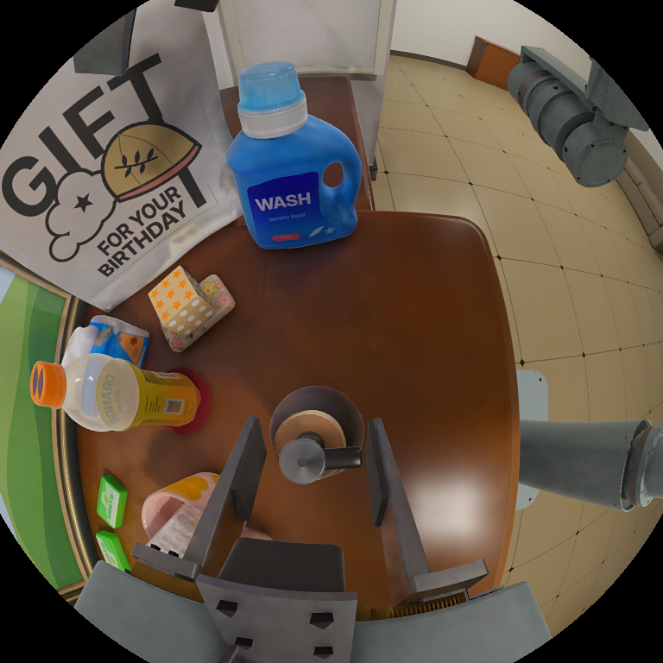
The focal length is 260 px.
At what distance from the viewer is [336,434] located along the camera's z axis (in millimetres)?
128

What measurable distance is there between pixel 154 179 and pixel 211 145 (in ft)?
0.271

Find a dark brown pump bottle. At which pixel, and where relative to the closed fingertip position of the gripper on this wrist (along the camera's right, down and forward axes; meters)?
[314, 408], offset (-0.002, -0.011, 0.025)

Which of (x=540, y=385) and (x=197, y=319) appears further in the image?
(x=540, y=385)

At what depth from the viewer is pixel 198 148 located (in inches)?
9.12

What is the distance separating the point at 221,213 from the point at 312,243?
142mm

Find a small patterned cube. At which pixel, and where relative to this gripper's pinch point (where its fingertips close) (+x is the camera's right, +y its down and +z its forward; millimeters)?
(177, 292), offset (-166, -106, 118)

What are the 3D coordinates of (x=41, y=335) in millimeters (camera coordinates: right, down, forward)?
(-472, 6, 232)

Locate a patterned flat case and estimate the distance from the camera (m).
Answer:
(218, 302), 0.313 m

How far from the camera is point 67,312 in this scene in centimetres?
28.7

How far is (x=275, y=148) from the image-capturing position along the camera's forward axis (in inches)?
7.62

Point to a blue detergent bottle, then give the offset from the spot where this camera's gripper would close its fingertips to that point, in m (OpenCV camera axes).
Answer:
(299,142), offset (-0.019, -0.234, 0.052)

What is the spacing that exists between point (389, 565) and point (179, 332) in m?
0.309

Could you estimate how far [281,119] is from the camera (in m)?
0.165

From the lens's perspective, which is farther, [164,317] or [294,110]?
[164,317]

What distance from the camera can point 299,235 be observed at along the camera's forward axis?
1.059ft

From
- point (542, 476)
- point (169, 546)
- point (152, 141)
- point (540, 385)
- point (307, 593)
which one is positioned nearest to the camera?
point (307, 593)

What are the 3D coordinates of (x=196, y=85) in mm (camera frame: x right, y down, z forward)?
(-141, -257, 157)

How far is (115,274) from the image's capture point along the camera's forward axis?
0.283 meters

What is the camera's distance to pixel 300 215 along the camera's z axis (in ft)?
0.947

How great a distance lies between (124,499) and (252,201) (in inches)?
17.98
